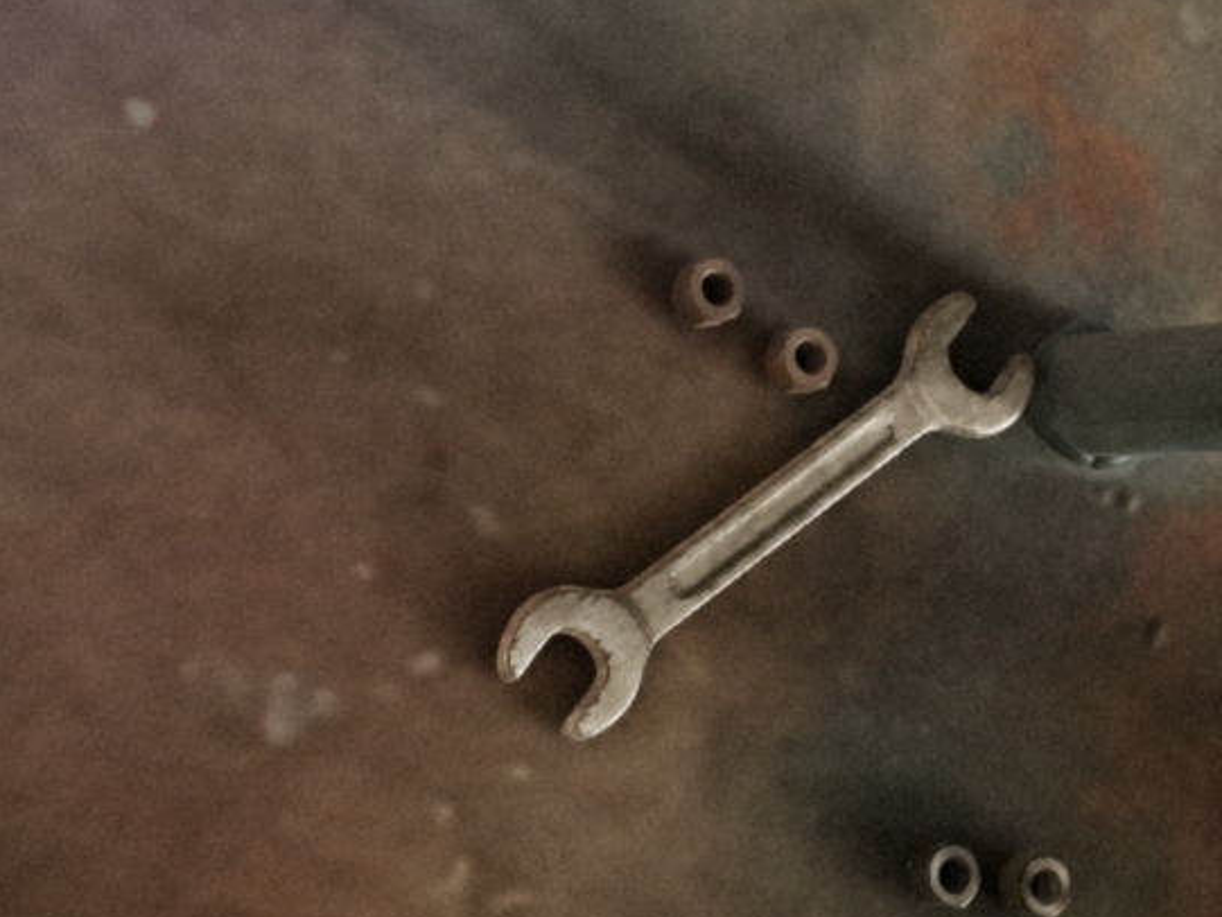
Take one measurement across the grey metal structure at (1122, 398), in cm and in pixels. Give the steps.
Physical span ≈ 3.5 cm
Edges: (1122, 329), (1122, 463)
Apparent span = 463 - 329 = 134 px
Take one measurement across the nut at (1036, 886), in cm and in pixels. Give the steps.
Physical span ≈ 1.7 cm
Edges: (998, 886), (1070, 886)
Apparent span = 1070 - 998 = 72 px
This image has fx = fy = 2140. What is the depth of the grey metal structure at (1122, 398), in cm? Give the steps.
Depth = focal length × physical span / apparent span = 2140 × 3.5 / 134 = 55.9 cm
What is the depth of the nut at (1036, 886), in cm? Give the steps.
Depth = focal length × physical span / apparent span = 2140 × 1.7 / 72 = 50.5 cm
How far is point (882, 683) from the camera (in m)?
0.510
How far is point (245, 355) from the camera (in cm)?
45.8
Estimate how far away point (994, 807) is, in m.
0.518
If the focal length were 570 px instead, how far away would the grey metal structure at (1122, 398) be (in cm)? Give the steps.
Depth = focal length × physical span / apparent span = 570 × 3.5 / 134 = 14.9 cm
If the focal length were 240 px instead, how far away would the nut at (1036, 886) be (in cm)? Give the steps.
Depth = focal length × physical span / apparent span = 240 × 1.7 / 72 = 5.7 cm
